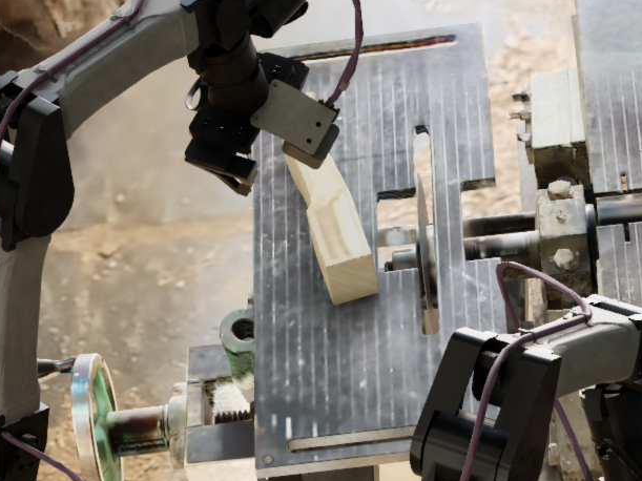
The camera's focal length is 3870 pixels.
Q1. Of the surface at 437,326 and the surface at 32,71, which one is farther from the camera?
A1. The surface at 437,326.

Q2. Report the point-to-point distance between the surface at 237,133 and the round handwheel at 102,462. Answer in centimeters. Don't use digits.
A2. Fifty-six centimetres.

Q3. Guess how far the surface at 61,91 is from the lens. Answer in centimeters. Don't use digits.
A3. Three hundred thirty-nine centimetres.

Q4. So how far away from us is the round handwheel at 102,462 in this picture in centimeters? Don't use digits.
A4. Four hundred five centimetres.

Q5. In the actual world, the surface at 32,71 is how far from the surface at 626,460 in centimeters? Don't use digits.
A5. Sixty-three centimetres.

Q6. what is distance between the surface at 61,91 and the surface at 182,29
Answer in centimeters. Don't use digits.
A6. Fourteen centimetres.

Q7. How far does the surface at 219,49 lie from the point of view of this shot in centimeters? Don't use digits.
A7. Three hundred fifty-five centimetres.

